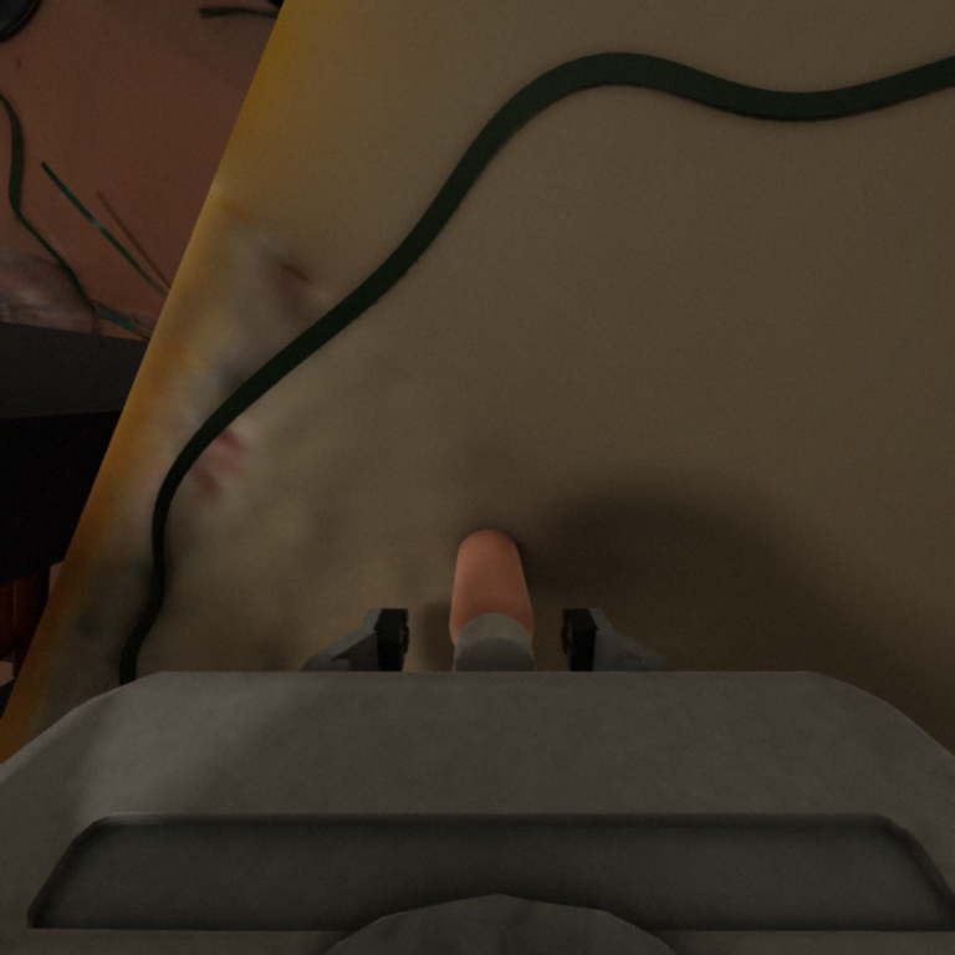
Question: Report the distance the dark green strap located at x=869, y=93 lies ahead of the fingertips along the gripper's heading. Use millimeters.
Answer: 58 mm.

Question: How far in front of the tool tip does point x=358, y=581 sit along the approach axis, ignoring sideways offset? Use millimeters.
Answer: 63 mm.

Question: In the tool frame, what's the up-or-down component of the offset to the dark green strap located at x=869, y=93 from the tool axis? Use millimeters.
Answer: 216 mm up.

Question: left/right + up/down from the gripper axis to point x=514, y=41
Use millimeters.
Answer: 13 mm right / 237 mm up.

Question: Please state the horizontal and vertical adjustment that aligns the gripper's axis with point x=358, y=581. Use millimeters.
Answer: 71 mm left / 15 mm down.

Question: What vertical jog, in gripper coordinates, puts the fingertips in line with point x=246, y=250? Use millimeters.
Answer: 156 mm up.

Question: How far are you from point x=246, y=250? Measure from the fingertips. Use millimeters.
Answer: 202 mm.

